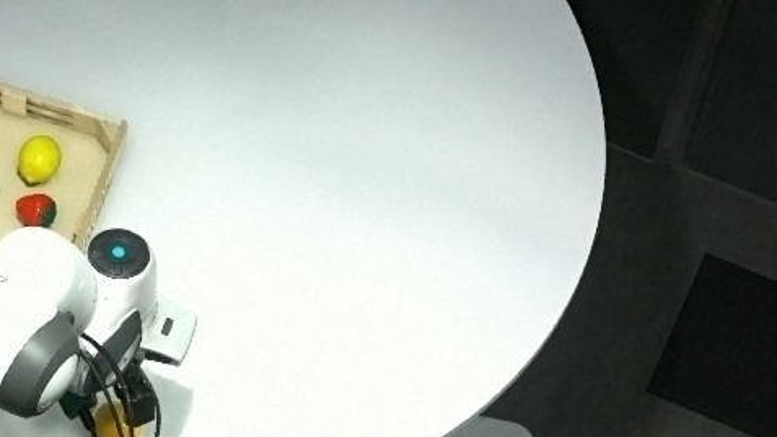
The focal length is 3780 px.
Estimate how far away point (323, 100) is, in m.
4.700
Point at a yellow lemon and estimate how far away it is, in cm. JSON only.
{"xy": [46, 155], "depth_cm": 458.4}
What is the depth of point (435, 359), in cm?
455.3
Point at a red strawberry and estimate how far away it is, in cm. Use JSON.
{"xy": [39, 212], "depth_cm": 456.1}
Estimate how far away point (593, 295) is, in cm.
545.0
